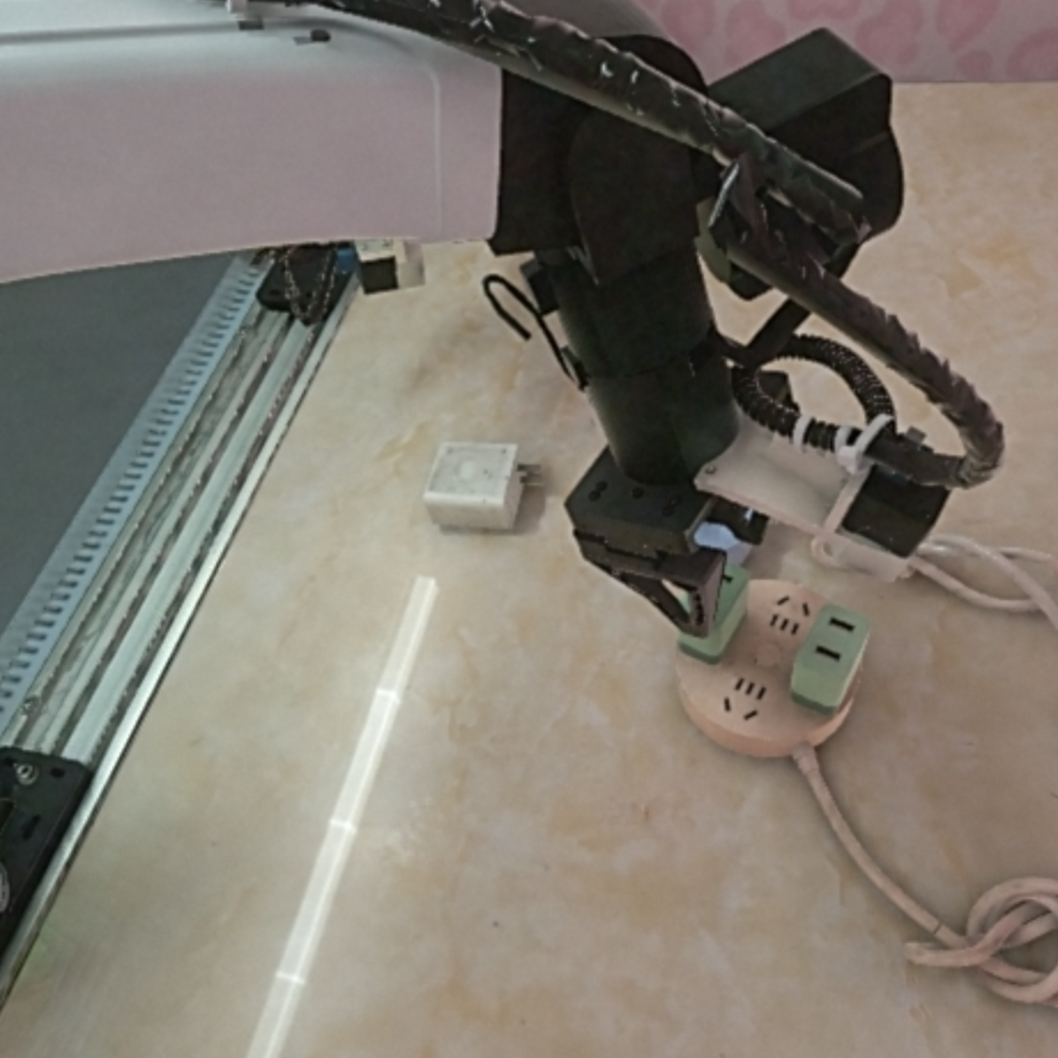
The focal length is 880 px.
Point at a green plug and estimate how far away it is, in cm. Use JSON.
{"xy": [813, 670], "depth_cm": 43.4}
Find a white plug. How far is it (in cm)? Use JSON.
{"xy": [465, 495], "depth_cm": 57.8}
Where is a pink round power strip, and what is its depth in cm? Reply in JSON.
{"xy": [734, 695], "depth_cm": 48.0}
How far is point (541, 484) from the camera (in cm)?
60.3
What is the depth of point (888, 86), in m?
0.289
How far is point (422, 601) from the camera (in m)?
0.578
